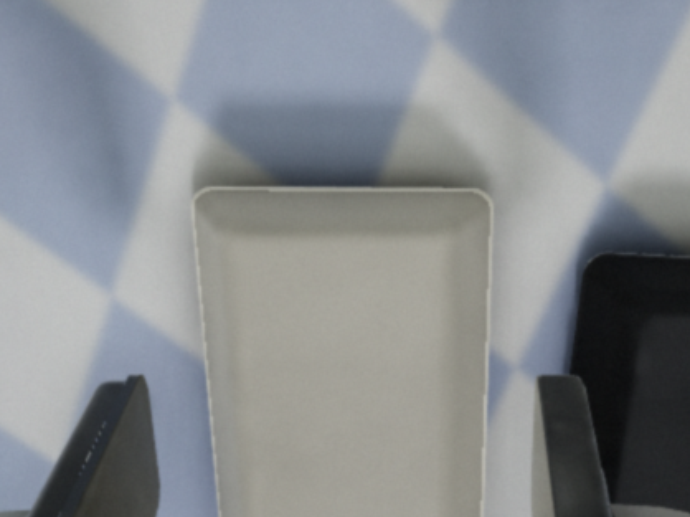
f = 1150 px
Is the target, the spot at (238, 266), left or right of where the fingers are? left
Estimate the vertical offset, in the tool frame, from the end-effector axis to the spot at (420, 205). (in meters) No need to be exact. 0.03 up
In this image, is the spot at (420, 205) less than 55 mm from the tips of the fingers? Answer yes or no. yes
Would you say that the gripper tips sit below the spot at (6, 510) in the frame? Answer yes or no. no
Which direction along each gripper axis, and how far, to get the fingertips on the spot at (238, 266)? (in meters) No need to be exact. 0.01 left, then 0.02 up, then 0.01 forward
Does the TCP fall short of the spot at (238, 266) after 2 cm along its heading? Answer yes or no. no
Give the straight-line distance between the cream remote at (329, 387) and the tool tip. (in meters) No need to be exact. 0.01
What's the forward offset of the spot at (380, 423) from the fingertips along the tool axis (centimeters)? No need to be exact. 1
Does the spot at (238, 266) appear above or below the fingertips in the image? above
